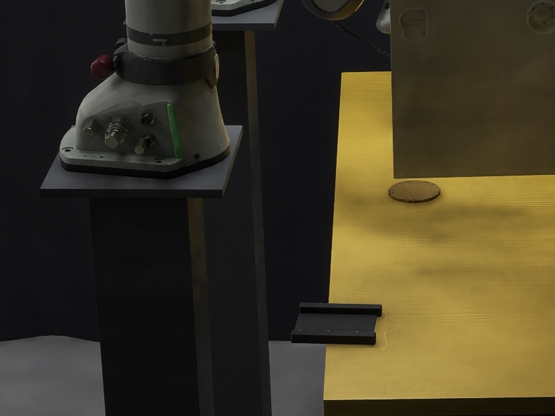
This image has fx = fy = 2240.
pixel (385, 92) camera distance (cm) = 375
distance camera to the round brown coaster at pixel (431, 190) (cm) = 334
pixel (230, 389) distance from lens (cm) = 377
distance between pixel (385, 92) and the round brown coaster at pixel (431, 190) (cm) = 44
viewer distance to pixel (451, 252) (cm) = 315
